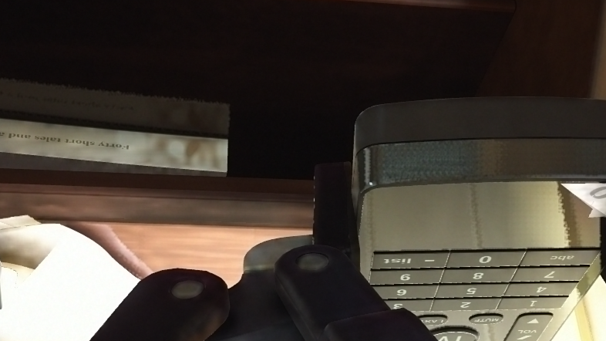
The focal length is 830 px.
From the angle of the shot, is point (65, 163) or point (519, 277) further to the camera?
point (65, 163)

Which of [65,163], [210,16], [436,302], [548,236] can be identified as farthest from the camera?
[65,163]

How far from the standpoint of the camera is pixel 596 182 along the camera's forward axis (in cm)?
13.0

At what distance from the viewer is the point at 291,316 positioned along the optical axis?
0.117m

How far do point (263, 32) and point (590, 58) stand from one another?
0.151 metres

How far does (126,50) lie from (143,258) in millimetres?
122

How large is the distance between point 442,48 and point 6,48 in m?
0.205

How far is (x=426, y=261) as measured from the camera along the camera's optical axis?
0.503ft

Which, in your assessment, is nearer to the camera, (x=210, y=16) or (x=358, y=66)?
(x=210, y=16)

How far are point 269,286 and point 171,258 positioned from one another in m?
0.190

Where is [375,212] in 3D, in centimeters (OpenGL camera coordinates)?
(1.2, -0.7, -13.7)

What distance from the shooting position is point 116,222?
288mm

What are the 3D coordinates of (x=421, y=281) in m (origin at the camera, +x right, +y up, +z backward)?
(0.023, -0.021, -0.161)

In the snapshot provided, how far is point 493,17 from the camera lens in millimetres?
376

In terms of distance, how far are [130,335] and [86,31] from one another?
0.294 m

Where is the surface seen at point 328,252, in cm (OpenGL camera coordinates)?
(0.4, -1.2, -12.5)

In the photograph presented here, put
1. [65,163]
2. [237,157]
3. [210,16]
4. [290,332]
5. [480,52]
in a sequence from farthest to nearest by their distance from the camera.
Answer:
[237,157], [65,163], [480,52], [210,16], [290,332]

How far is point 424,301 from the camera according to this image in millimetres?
170

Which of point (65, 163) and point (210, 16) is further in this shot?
point (65, 163)

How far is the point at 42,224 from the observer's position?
28.1 centimetres

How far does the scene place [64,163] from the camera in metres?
0.432

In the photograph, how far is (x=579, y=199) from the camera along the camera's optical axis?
135mm
